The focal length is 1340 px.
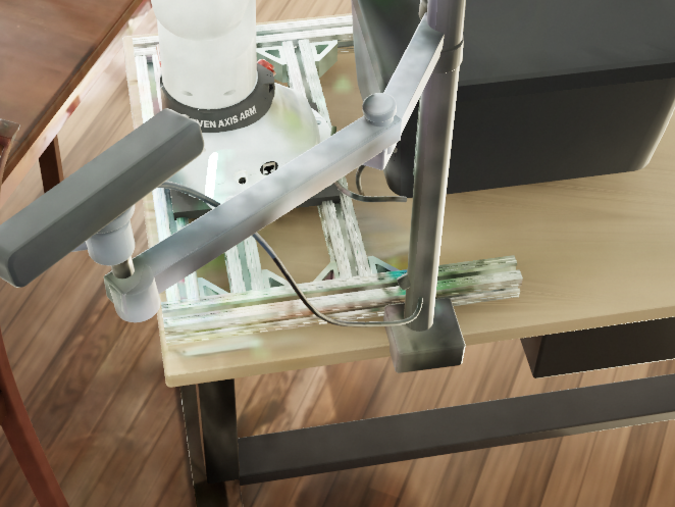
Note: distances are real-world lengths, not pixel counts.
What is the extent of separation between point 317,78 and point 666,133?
472mm

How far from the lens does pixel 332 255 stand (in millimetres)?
1603

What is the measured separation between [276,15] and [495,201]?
5.072 ft

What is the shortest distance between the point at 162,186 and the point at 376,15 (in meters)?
0.66

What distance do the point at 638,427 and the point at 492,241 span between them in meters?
0.89

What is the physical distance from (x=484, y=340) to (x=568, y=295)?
0.389 ft

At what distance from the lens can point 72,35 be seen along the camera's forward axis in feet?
6.27

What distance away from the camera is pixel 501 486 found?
2321mm

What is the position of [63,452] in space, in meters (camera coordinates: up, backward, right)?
(-0.345, -2.333, -0.475)

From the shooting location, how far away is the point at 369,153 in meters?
1.10

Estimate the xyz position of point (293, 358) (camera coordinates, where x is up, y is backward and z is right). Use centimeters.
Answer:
(-12.0, -153.4, -5.1)

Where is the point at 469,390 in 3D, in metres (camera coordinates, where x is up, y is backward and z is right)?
(-0.250, -2.452, 0.241)

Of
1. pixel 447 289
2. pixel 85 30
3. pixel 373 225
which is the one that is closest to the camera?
pixel 447 289

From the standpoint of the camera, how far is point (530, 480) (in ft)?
7.64

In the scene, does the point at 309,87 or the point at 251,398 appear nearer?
the point at 309,87

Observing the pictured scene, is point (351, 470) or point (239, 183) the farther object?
point (351, 470)

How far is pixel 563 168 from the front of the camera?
165.8 cm

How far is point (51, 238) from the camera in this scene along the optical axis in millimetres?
874

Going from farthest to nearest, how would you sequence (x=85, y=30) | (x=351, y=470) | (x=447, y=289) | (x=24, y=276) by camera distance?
(x=351, y=470) → (x=85, y=30) → (x=447, y=289) → (x=24, y=276)

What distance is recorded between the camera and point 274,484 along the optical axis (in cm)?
230.8

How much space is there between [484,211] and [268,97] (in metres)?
0.32

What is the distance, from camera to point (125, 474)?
90.89 inches

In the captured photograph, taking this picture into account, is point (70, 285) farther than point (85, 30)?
Yes
